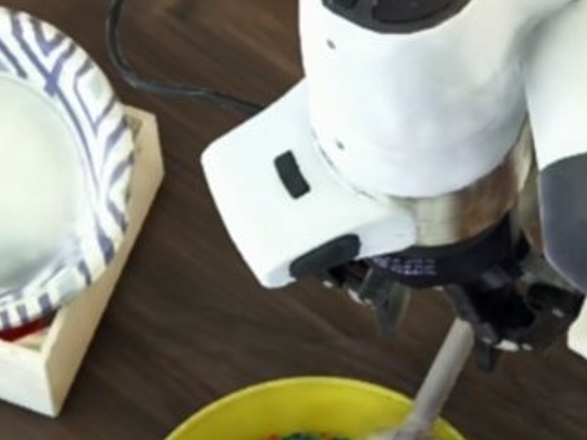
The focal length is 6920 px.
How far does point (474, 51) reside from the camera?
268.7 cm

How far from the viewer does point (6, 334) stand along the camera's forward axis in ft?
10.30

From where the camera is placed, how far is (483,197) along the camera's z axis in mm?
2791

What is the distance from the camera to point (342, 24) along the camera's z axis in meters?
2.68

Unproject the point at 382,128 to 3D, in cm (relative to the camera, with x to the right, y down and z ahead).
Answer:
(3.5, -3.6, 272.4)

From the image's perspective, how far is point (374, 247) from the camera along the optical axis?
2.81m

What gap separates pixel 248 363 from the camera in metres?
3.16

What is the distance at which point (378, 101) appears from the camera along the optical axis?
270.5cm

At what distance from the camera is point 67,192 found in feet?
10.32

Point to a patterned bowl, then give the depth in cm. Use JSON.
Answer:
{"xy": [2, 172], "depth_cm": 315.0}
